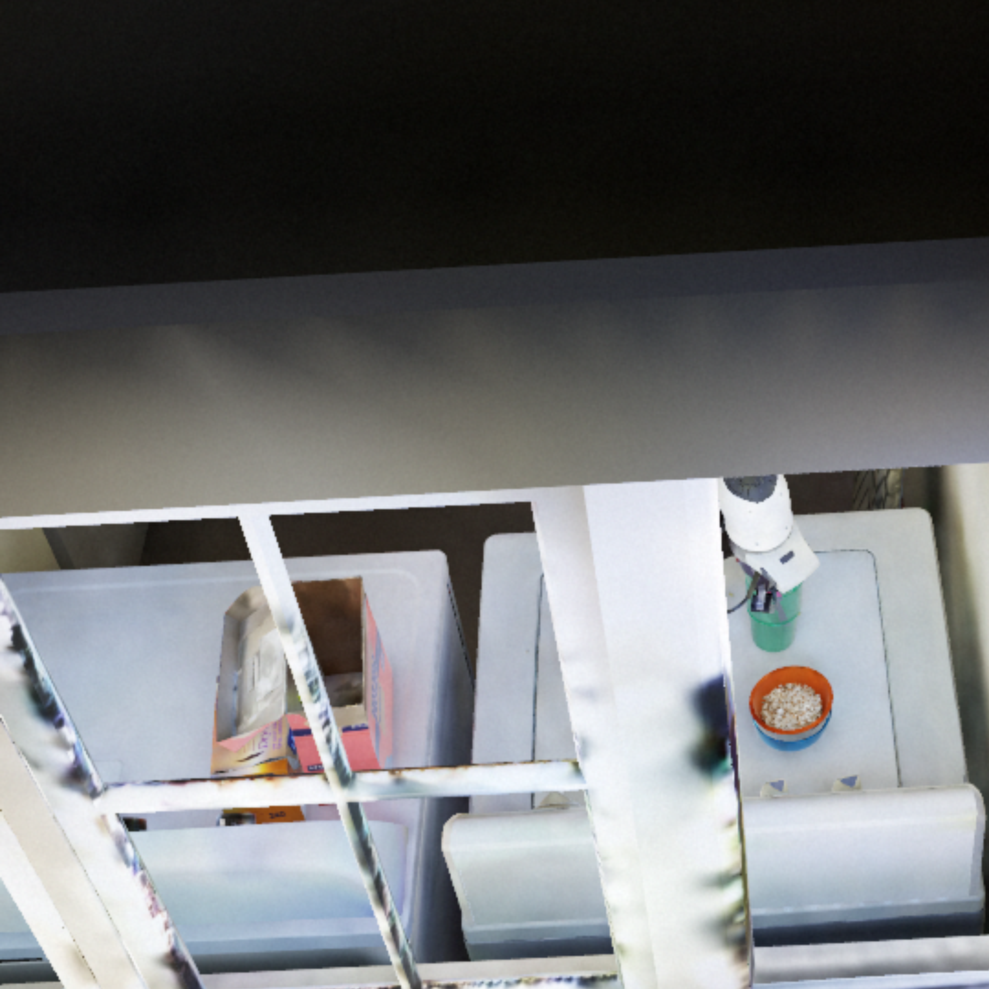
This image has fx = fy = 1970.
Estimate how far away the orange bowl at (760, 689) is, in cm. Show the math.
Real span ≈ 11.5 cm
Edges: (749, 699), (833, 699)
Apparent span = 833 − 749 = 84 px
Depth = focal length × real span / apparent span = 1970 × 11.5 / 84 = 269.7 cm
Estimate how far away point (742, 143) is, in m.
1.476
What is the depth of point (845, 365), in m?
1.507
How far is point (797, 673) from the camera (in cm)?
274.5
